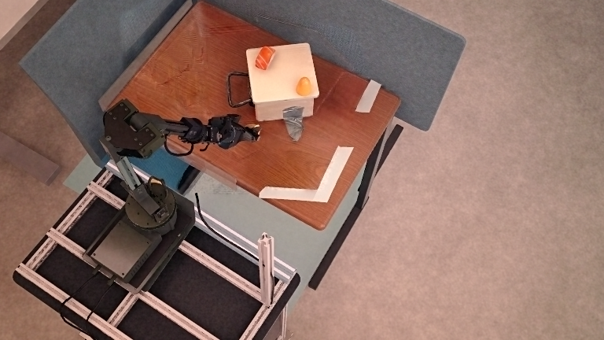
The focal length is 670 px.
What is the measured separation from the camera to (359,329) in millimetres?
2042

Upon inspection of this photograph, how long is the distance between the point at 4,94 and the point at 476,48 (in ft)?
5.62

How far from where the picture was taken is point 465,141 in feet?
7.67

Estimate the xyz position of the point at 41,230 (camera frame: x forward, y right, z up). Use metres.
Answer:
(2.140, -0.832, -0.192)

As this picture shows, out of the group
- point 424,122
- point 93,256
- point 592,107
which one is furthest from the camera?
point 592,107

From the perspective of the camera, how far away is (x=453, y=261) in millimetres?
2147

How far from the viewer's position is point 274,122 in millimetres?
1582

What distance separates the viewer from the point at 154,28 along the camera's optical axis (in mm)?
1739

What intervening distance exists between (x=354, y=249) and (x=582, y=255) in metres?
0.74

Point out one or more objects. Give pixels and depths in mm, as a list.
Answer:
- silver duct tape [296, 123]: 1582 mm
- box [270, 92]: 1498 mm

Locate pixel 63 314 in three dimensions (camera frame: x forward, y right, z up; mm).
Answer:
(1401, -498, -301)

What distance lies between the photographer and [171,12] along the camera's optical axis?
1.78 m

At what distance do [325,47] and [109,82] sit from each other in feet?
1.77

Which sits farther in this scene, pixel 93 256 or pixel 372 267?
pixel 372 267

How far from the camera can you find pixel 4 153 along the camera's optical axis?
2.21 m

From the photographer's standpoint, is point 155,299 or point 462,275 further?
point 462,275

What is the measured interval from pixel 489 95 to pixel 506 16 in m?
0.38

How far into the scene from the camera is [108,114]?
44.12 inches
